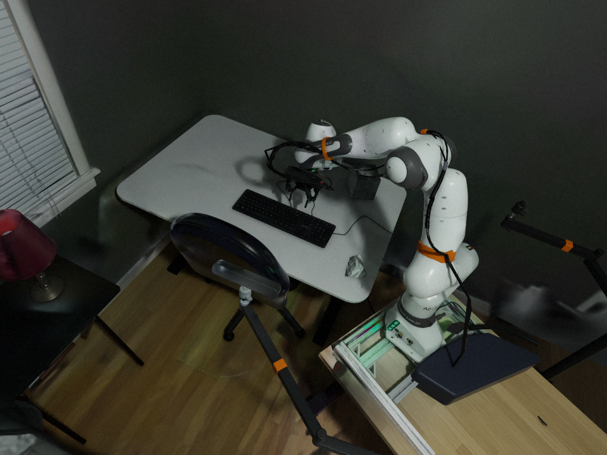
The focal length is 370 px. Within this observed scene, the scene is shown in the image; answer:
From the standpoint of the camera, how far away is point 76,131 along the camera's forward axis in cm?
138.6

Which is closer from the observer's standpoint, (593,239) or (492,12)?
(492,12)

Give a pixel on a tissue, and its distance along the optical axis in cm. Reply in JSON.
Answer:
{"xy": [353, 269], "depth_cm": 144.3}

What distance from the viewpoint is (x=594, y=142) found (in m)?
1.452

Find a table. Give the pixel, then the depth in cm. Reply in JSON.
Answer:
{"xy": [22, 317], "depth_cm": 127.0}

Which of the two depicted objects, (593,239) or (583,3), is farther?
(593,239)

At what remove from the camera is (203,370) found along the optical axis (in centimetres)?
186.9

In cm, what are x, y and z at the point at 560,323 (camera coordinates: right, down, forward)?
(147.8, 55.3, 212.4)

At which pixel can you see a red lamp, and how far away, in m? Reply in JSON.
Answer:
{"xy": [22, 252], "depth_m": 1.109}

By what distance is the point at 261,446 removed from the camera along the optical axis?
5.518ft

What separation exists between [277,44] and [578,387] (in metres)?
2.458

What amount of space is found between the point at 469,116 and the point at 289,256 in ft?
3.190

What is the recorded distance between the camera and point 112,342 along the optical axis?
6.235 ft

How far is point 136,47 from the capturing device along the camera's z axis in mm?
1512

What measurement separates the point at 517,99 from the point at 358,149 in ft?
2.708

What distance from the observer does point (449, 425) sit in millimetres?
1163

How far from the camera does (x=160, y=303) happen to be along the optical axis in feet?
6.827

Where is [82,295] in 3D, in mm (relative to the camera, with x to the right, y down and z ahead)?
(-809, 249, 1352)

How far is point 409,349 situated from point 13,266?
4.183 feet

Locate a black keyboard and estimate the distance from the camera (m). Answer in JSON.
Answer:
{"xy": [280, 220], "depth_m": 1.633}

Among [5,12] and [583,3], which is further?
[583,3]
